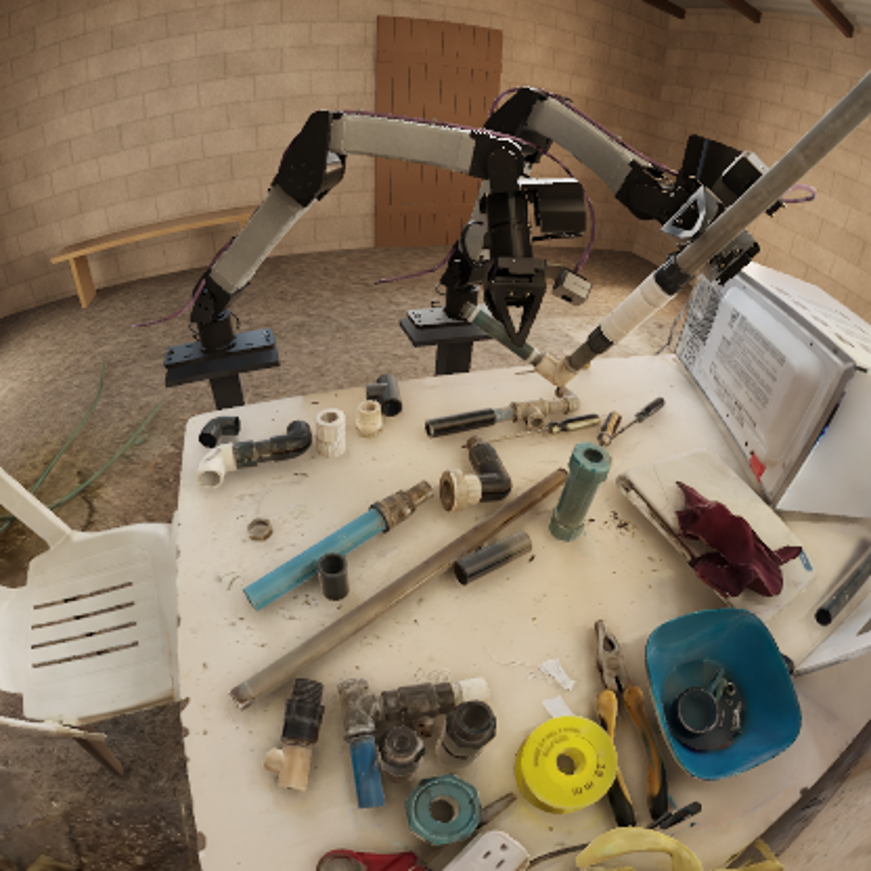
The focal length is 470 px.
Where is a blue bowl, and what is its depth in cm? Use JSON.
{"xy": [666, 662], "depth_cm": 38.4}
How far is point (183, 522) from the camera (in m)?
0.52
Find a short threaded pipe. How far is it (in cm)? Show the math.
Position in the image: (482, 317)
Edge pixels: (463, 306), (539, 361)
Size in the image = √((539 - 463)² + (361 - 306)²) = 94 px
Real size ≈ 11.5 cm
Distance from the camera = focal length × real size / size in the image = 470 × 11.5 / 94 = 57.5 cm
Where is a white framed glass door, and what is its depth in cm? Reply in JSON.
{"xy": [859, 648], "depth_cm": 27.6}
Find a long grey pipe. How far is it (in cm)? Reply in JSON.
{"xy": [725, 227], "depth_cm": 28.3}
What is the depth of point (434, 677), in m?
0.40
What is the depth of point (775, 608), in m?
0.39
